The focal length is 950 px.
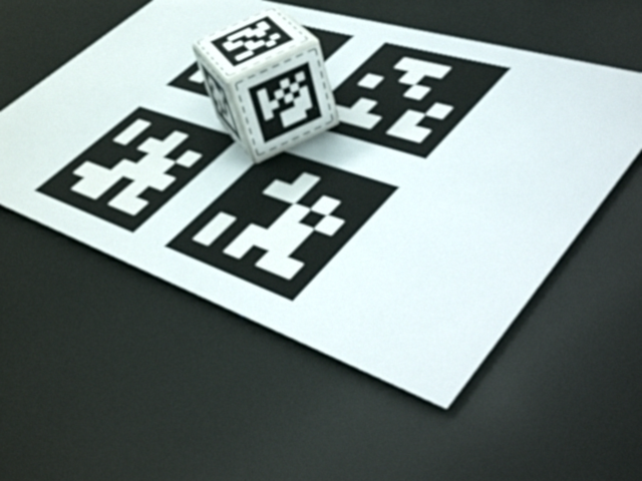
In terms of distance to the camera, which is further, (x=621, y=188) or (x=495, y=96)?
(x=495, y=96)

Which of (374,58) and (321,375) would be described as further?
(374,58)

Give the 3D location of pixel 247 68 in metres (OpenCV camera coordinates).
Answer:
(-0.021, -0.048, 0.264)

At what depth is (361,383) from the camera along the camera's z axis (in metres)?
0.216

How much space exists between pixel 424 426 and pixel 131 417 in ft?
0.229

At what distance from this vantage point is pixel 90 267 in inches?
10.57

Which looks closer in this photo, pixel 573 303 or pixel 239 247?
pixel 573 303

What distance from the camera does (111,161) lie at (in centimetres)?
30.0

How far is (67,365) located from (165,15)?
6.82 inches

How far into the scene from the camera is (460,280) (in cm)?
22.9

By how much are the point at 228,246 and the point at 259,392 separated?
0.051 metres

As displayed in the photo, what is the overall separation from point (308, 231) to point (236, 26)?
0.234 ft

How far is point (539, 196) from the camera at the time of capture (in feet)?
0.802

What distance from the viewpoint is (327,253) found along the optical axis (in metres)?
0.247

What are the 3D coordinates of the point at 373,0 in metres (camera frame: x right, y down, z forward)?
(0.019, -0.087, 0.345)

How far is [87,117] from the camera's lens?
324 millimetres

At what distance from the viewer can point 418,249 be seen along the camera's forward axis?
0.240m
